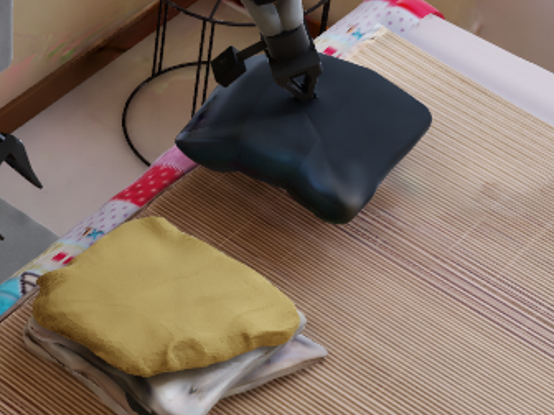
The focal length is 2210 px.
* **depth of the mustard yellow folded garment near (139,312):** 9 feet.
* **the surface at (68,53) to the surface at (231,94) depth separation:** 3 feet.
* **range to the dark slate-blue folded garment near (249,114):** 10 feet.
